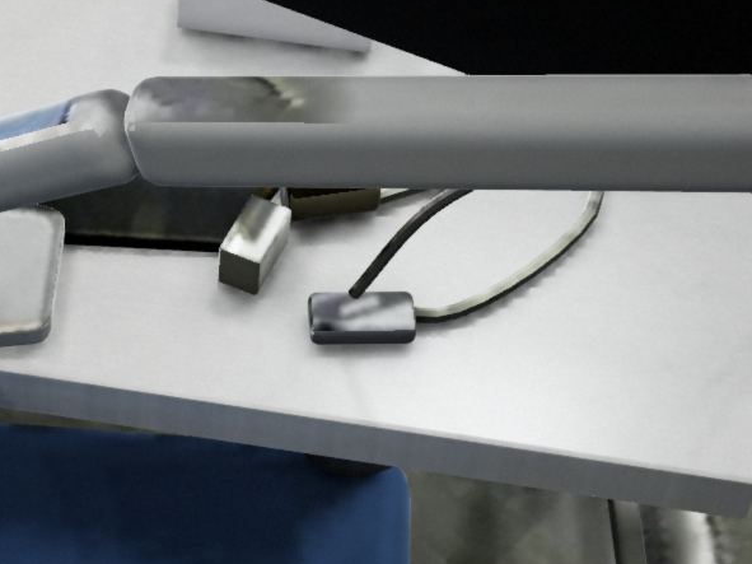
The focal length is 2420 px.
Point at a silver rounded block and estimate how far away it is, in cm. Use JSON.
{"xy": [331, 318], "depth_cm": 105.2}
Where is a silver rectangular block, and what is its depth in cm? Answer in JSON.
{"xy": [242, 248], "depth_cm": 105.7}
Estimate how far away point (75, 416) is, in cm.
105.9
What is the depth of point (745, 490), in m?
1.031
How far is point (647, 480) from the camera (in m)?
1.036
